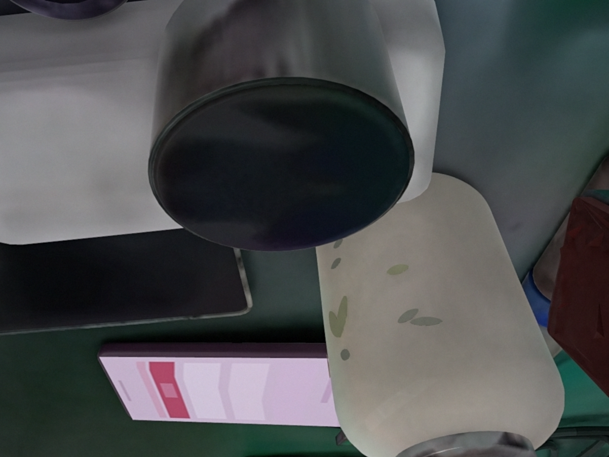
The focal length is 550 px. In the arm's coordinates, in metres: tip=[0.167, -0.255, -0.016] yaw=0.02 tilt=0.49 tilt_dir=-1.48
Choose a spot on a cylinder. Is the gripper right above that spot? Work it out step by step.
Cylinder: pixel (271, 103)
Going straight down, the gripper lands at: (251, 108)
Gap right in the image ≈ 0.003 m
Gap up in the image ≈ 0.001 m
Image right, in the arm's axes = (cos(yaw), sin(yaw)) = (cos(0.02), sin(0.02)) = (1.000, 0.020)
Image up, in the arm's axes = (-sin(yaw), cos(yaw)) = (-0.020, 1.000)
Move = gap right × image right + gap up × image up = 0.003 × (1.000, 0.020) + 0.001 × (-0.020, 1.000) = (0.003, 0.001) m
Target = tip + move = (0.167, -0.255) + (0.003, 0.001) = (0.170, -0.254) m
Distance to move = √(0.003² + 0.001²) = 0.003 m
Lined up (within 0.02 m)? 0.003 < 0.02, so yes
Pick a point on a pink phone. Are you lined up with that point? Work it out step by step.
Pink phone: pixel (291, 395)
Going straight down, the gripper lands at: (251, 108)
Gap right in the image ≈ 0.020 m
Gap up in the image ≈ -0.224 m
Image right, in the arm's axes = (cos(yaw), sin(yaw)) = (cos(0.02), sin(0.02)) = (1.000, 0.020)
Image up, in the arm's axes = (-sin(yaw), cos(yaw)) = (-0.020, 1.000)
Move = gap right × image right + gap up × image up = 0.020 × (1.000, 0.020) + (-0.224) × (-0.020, 1.000) = (0.024, -0.224) m
Target = tip + move = (0.167, -0.255) + (0.024, -0.224) = (0.191, -0.479) m
Distance to move = √(0.024² + (-0.224)²) = 0.225 m
Lined up (within 0.02 m)? 0.225 ≥ 0.02, so no
